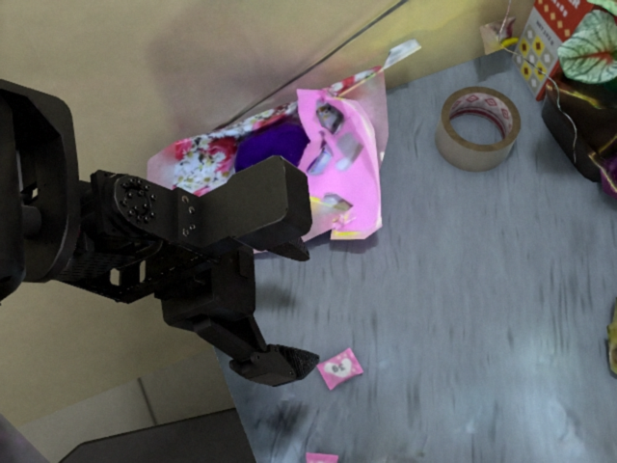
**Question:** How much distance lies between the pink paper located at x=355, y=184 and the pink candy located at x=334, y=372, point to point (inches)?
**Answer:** 8.1 inches.

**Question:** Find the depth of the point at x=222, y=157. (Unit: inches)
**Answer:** 29.5 inches.

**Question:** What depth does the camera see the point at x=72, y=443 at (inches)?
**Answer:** 53.4 inches.

